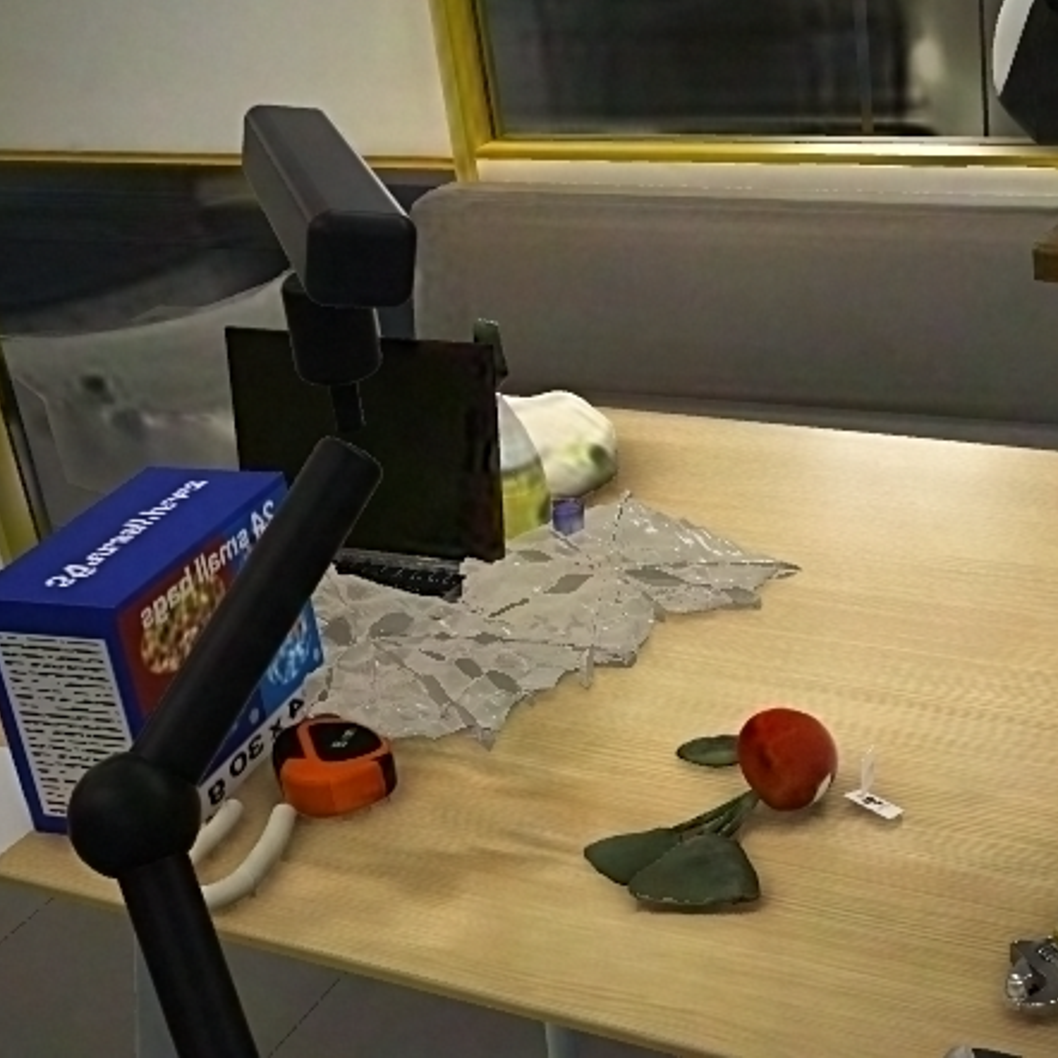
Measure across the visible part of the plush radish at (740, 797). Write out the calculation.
True size ≈ 17.9 cm
Opposite edges: (645, 900), (814, 718)
Size in the image = sqrt((814 - 645)^2 + (900 - 718)^2) = 248 px
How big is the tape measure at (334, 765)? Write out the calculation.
True size ≈ 8.7 cm
Opposite edges: (275, 780), (392, 751)
Size in the image = sqrt((392 - 275)^2 + (780 - 751)^2) = 121 px
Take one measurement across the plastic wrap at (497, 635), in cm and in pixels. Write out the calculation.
True size ≈ 43.7 cm
Opposite edges: (304, 682), (792, 564)
Size in the image = sqrt((792 - 304)^2 + (682 - 564)^2) = 502 px
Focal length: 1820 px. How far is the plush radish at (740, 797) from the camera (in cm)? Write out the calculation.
Depth = focal length * true size / size in the image = 1820 * 17.9 / 248 = 131.4 cm
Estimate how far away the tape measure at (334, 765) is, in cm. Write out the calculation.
Depth = focal length * true size / size in the image = 1820 * 8.7 / 121 = 130.9 cm
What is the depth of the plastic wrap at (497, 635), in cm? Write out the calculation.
Depth = focal length * true size / size in the image = 1820 * 43.7 / 502 = 158.4 cm
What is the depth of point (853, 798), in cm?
129.8
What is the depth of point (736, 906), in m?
1.22
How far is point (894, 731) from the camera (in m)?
1.40
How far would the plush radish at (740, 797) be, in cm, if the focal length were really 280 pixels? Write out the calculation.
Depth = focal length * true size / size in the image = 280 * 17.9 / 248 = 20.2 cm
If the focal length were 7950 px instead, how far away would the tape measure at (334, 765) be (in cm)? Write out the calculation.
Depth = focal length * true size / size in the image = 7950 * 8.7 / 121 = 571.6 cm
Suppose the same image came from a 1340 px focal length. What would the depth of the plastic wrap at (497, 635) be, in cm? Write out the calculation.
Depth = focal length * true size / size in the image = 1340 * 43.7 / 502 = 116.6 cm
